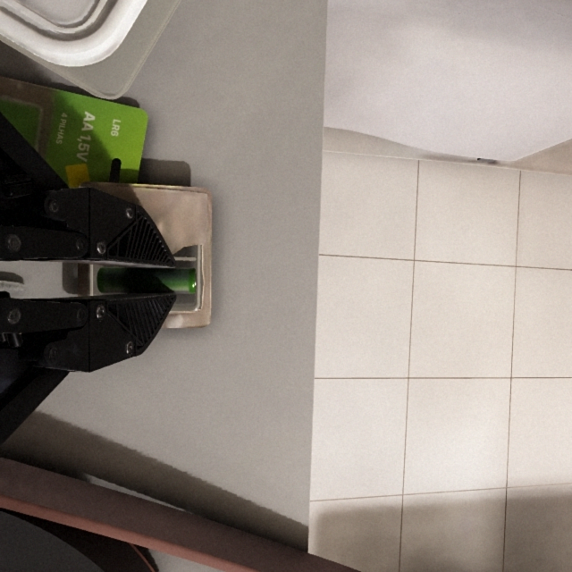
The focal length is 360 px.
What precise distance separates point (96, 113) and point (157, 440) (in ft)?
0.597

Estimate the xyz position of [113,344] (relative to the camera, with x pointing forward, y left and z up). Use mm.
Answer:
(135, 65, -22)

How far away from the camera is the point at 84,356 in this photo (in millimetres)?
118

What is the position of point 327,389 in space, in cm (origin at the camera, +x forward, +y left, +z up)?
(130.2, -15.1, -37.4)

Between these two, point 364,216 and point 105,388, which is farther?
point 364,216

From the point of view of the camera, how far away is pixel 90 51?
0.144 meters

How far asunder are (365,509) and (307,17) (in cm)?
152.1

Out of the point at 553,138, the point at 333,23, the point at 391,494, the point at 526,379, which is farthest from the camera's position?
the point at 526,379

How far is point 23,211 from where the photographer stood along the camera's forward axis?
0.340ft

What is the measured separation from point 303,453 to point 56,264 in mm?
178

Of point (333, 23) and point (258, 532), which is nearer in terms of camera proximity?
point (258, 532)

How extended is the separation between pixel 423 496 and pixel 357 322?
72.2 cm

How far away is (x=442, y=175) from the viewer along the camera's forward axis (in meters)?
1.369

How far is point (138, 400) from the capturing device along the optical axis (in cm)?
20.3

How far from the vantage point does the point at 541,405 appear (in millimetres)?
1458

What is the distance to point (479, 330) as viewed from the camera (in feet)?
4.610

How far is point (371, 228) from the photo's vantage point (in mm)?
1323

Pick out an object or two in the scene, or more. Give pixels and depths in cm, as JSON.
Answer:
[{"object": "green battery", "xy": [123, 281], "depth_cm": 18.5}]
